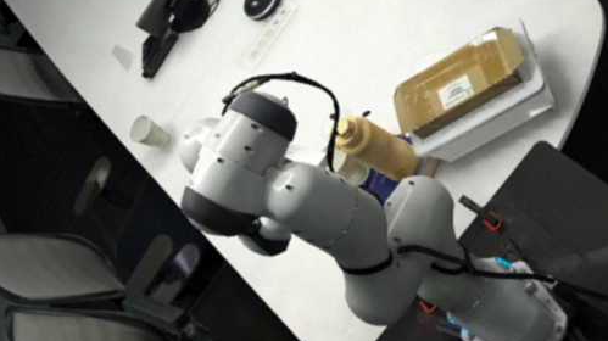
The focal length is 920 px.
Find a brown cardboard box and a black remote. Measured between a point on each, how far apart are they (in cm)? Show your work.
Brown cardboard box: at (412, 98), depth ≈ 206.0 cm
Black remote: at (148, 71), depth ≈ 302.8 cm
Difference across the image ≈ 80.1 cm
Depth difference = 302.8 - 206.0 = 96.8 cm
Total distance = sqrt(difference across the image^2 + depth difference^2) = sqrt(80.1^2 + 96.8^2) = 125.6 cm
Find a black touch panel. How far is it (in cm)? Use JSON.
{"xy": [187, 20], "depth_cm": 296.7}
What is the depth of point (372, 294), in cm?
143.4
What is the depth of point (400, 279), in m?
1.435
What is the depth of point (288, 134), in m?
1.311
